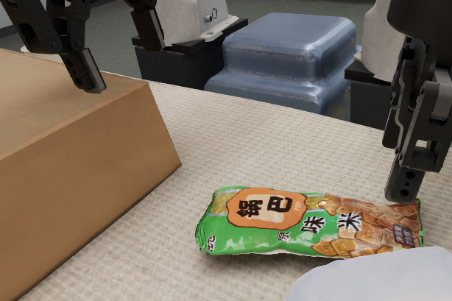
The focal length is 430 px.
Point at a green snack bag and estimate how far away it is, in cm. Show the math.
Pixel: (260, 226)
Opposite edges: (200, 219), (421, 225)
Size in pixels = sqrt((421 - 200)^2 + (225 - 219)^2) = 221 px
Real size: about 19.3 cm
Depth = focal length * real size / size in pixels = 430 * 19.3 / 221 = 37.6 cm
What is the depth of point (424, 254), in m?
0.226
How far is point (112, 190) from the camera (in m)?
0.422
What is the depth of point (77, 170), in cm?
38.6
